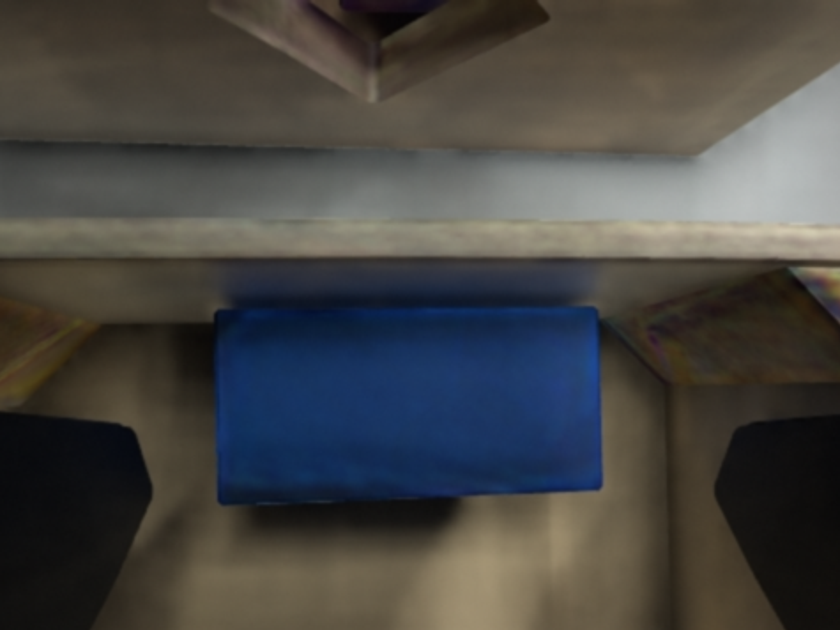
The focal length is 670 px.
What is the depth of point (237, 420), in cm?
9.6
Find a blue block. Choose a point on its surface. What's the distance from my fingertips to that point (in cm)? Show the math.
Where the fingertips would meet: at (434, 456), depth ≈ 8.6 cm
Blue block: at (329, 425), depth ≈ 9.8 cm
Forward = object depth − fingertip depth = 9.8 − 8.6 = 1.2 cm
Right of the fingertips ≈ -1.5 cm
Down from the fingertips ≈ -0.3 cm
Total distance = √(forward² + right² + down²) = √(1.2² + (-1.5)² + (-0.3)²) = 1.9 cm
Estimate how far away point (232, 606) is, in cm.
12.3
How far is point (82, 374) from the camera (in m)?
0.121
